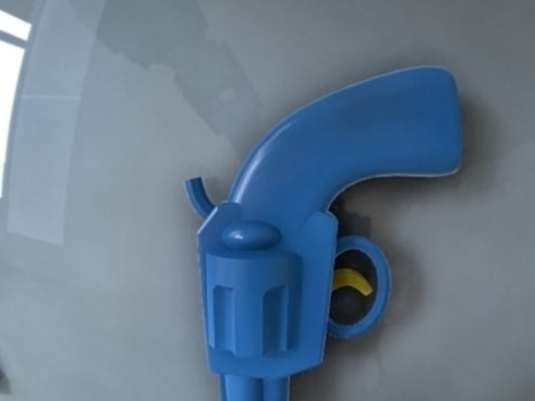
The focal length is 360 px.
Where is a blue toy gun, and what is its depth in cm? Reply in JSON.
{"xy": [278, 291], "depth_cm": 10.0}
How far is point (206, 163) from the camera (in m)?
0.116
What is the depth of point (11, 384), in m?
0.143
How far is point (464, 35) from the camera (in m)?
0.101
